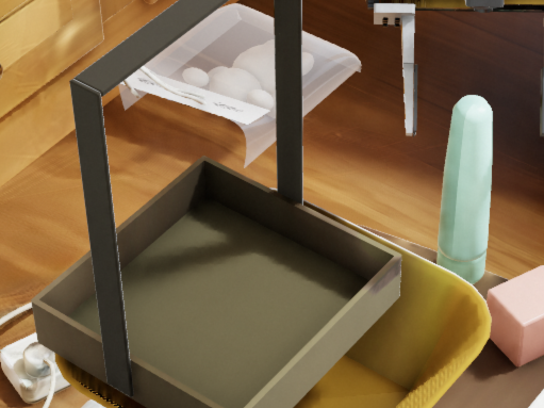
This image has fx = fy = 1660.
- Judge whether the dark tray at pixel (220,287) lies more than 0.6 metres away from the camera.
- Yes
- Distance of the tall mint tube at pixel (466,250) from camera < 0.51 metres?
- No
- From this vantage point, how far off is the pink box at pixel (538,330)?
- 1.10 metres
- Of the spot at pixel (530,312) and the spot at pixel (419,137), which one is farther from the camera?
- The spot at pixel (419,137)
